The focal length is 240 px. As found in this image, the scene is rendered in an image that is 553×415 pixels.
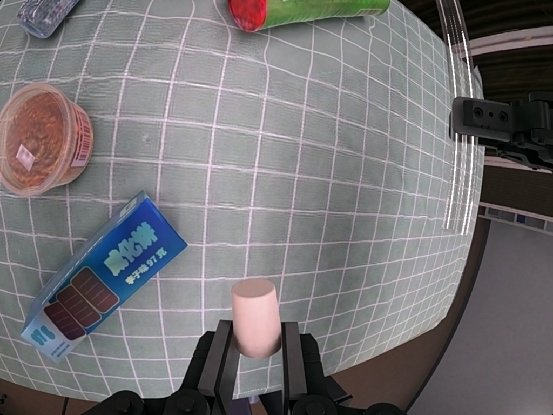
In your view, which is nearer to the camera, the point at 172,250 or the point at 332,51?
the point at 172,250

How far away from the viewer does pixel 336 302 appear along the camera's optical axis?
320mm

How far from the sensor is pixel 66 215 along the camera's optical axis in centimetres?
16.6

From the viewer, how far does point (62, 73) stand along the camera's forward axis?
13.7 centimetres

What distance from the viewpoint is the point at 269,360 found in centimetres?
29.2

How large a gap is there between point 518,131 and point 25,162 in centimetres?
30.7

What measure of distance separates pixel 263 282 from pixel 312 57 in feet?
0.853

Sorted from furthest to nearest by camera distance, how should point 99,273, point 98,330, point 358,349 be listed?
point 358,349 → point 98,330 → point 99,273

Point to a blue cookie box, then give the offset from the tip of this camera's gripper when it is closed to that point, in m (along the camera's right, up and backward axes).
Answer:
[132,265], offset (-0.107, 0.011, -0.076)

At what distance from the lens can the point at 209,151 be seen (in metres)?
0.215

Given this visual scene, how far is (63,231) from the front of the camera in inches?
6.51

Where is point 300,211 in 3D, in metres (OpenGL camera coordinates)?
(0.027, -0.005, -0.267)

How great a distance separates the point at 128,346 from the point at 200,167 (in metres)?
0.223

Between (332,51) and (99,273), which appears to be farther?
(332,51)

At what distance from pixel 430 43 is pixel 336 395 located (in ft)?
2.560

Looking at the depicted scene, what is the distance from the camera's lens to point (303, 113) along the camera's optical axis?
0.247 meters

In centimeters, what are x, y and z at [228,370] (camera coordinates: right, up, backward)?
(-1.7, -5.7, -6.8)

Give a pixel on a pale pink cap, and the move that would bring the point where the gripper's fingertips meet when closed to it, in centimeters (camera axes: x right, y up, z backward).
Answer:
[253,329], offset (-0.1, 1.5, 1.1)

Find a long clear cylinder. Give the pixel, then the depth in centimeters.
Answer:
(457, 82), 10.3 centimeters

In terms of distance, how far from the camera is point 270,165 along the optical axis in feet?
0.794
